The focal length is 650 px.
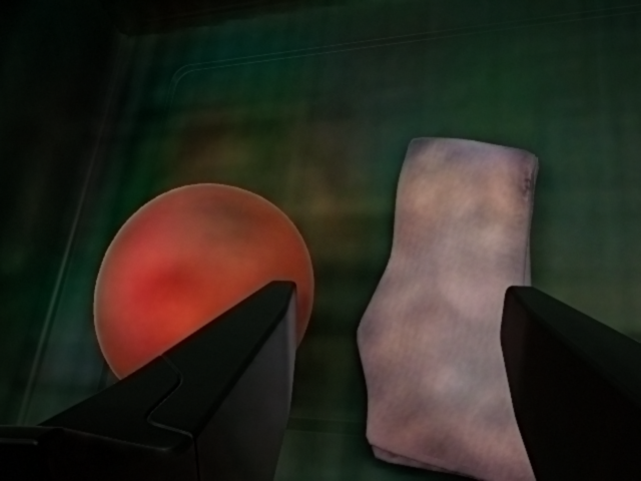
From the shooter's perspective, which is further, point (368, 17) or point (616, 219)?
point (368, 17)

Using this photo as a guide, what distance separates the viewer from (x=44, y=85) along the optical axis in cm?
27.2

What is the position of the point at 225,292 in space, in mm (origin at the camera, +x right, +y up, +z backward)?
(-25, -14, -175)

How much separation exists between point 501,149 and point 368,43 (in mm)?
81

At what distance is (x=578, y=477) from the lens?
7.8cm

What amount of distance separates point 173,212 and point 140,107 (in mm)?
131

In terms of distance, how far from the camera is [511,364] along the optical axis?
0.101m

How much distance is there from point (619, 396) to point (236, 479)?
1.66 inches

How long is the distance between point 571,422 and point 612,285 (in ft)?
0.439

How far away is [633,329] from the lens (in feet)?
0.633

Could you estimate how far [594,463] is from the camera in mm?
74

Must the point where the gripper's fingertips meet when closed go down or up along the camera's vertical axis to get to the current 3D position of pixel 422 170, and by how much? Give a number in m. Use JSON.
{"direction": "up", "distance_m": 0.036}

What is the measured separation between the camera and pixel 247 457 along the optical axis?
3.02 inches

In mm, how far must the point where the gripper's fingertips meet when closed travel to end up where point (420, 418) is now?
97

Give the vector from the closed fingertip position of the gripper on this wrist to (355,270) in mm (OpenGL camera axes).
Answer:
(-1, 2, -121)

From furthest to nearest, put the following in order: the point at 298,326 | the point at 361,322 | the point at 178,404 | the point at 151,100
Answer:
the point at 151,100 → the point at 361,322 → the point at 298,326 → the point at 178,404

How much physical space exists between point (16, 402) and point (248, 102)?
0.495 ft

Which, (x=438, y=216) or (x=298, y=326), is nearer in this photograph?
(x=298, y=326)

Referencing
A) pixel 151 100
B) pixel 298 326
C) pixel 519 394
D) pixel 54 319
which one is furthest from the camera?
pixel 151 100

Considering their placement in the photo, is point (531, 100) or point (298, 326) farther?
point (531, 100)

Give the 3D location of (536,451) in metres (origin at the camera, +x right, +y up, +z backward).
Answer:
(0.030, -0.029, -0.091)

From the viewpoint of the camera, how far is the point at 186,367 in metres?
0.072

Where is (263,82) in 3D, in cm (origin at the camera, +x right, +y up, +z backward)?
(-2.4, 6.7, -27.8)

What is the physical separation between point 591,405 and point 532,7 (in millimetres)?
211

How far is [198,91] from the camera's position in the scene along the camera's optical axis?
288 millimetres

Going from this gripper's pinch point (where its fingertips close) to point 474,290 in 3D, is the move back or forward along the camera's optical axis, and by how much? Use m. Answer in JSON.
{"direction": "forward", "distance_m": 0.097}

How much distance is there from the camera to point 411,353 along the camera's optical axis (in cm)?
20.6
